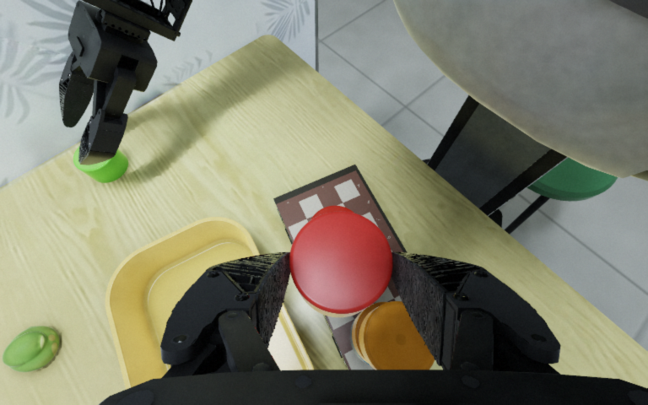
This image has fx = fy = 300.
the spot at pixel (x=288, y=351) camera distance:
352 millimeters.
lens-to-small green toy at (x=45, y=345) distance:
338 millimeters.
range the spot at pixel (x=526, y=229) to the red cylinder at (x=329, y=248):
1310 millimeters.
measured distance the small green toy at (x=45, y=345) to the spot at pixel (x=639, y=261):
1705 millimeters.
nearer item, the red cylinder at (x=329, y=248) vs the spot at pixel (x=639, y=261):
The red cylinder at (x=329, y=248).
